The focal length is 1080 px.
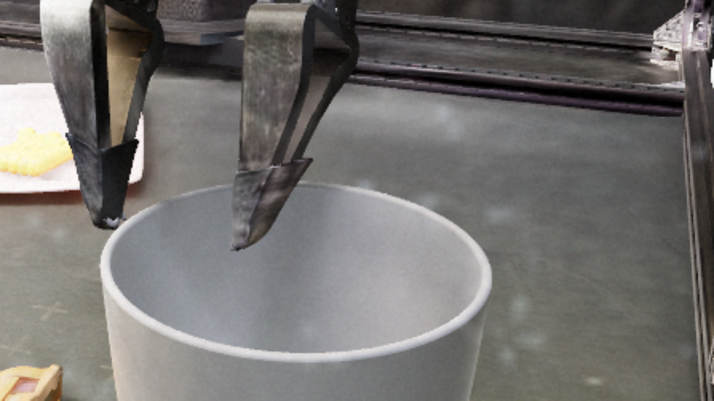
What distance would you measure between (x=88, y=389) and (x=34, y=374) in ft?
0.100

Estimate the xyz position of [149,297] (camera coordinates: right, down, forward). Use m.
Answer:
(-0.074, 0.035, 0.380)

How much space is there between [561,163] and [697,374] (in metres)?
0.267

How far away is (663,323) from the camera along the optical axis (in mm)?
555

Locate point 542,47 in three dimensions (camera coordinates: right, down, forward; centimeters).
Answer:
(17.1, -14.3, 103.7)

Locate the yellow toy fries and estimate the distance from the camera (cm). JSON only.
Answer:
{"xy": [24, 155], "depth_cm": 68.3}

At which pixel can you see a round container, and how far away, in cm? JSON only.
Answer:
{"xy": [336, 368], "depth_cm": 29.5}

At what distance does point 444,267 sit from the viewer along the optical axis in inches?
14.99

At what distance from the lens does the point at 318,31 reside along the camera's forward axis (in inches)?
13.63

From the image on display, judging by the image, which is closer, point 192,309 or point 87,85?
point 87,85

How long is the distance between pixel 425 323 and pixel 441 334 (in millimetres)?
85

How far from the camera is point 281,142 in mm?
337

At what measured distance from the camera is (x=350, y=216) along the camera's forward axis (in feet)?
1.322

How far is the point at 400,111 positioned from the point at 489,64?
173mm

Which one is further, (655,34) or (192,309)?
(655,34)

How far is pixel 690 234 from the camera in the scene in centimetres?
65.1

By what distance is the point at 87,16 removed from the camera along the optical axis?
34.3 centimetres

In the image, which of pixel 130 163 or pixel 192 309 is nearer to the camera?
pixel 130 163

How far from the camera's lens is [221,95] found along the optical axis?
0.869 meters
